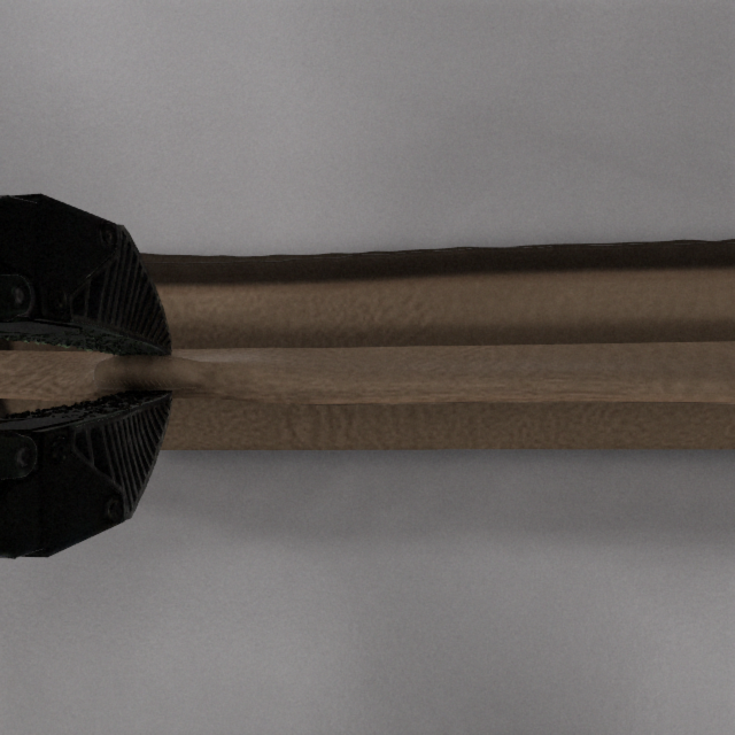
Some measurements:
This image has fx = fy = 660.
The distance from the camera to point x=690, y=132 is 262 millimeters.
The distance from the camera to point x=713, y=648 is 247 millimeters.
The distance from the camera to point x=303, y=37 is 286 millimeters.
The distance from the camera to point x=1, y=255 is 118 millimeters.
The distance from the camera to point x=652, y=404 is 240 millimeters.
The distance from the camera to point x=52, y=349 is 285 millimeters.
